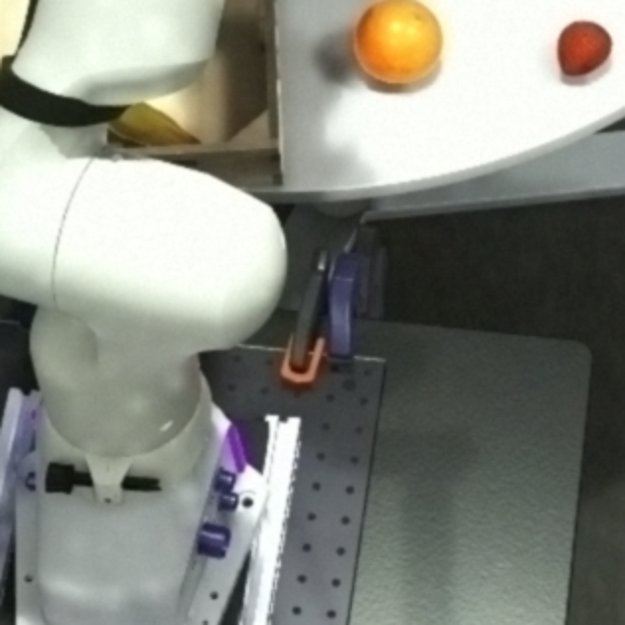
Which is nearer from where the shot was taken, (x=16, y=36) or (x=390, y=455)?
(x=390, y=455)

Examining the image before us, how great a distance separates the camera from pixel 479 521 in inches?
79.95

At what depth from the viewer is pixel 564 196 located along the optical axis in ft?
10.029

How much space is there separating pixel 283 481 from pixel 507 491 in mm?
172

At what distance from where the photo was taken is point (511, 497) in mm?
2040

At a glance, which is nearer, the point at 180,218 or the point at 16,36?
the point at 180,218

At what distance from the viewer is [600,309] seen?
299.6cm

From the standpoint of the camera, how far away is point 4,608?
194.3cm

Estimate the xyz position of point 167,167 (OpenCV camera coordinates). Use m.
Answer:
(-0.090, -0.090, 1.683)

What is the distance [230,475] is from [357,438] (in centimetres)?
17.1

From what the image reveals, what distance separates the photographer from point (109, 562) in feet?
6.142

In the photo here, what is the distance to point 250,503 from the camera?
1977 millimetres

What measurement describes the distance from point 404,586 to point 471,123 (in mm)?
423

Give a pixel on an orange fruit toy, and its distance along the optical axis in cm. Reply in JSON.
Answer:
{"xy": [406, 36], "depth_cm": 219.9}

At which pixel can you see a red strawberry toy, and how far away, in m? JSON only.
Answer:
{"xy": [586, 50], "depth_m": 2.212}

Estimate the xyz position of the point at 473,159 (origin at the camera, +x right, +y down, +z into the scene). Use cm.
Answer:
(13.1, -12.5, 220.5)

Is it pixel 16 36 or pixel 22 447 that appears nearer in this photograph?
pixel 22 447

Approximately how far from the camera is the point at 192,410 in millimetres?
1855

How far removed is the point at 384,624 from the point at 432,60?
492 millimetres
